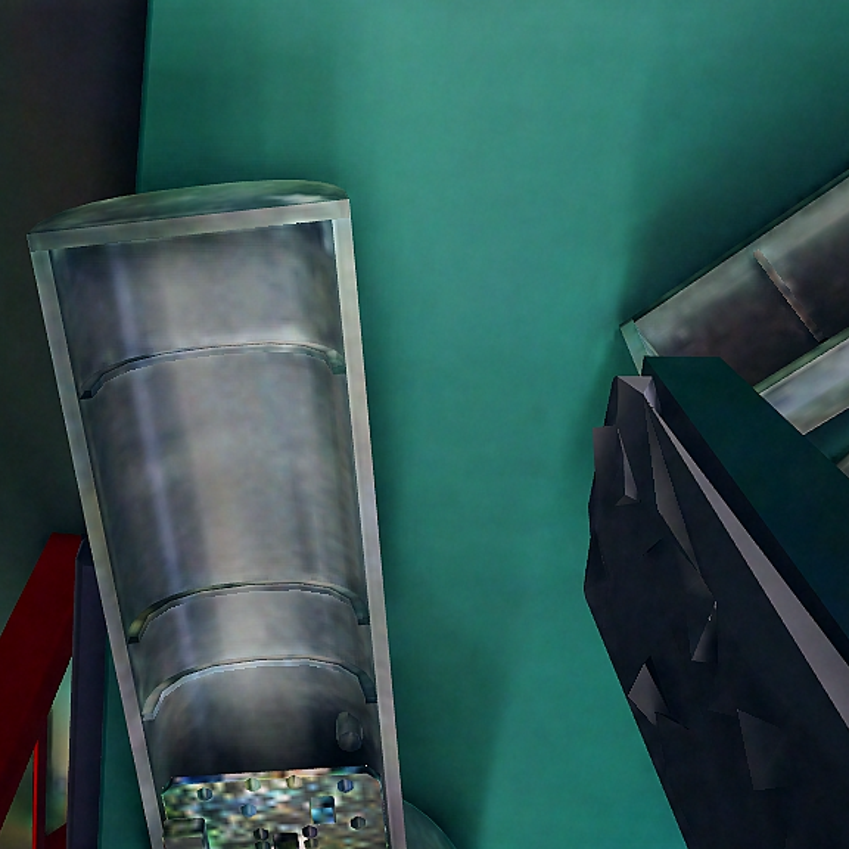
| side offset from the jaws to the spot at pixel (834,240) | 0.06 m to the right |
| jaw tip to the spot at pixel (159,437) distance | 0.06 m |
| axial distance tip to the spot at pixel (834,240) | 0.07 m |
